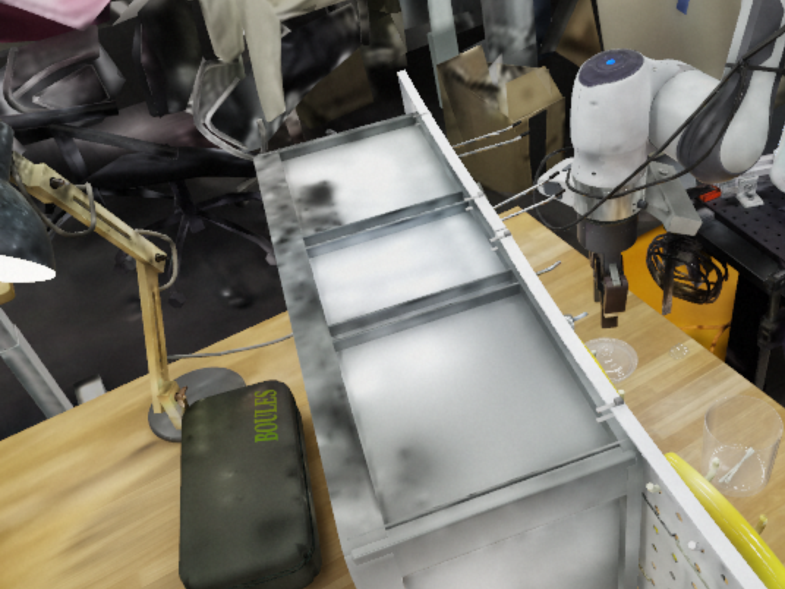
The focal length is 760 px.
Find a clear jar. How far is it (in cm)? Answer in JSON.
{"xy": [738, 466], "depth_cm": 88.7}
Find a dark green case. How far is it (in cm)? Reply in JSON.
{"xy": [223, 438], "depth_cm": 101.1}
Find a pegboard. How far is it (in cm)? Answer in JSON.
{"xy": [413, 262], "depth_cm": 72.6}
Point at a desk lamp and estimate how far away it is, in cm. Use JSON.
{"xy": [22, 245], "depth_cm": 75.9}
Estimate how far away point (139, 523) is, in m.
1.022
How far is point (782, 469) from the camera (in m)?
0.957
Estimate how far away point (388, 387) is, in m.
0.609
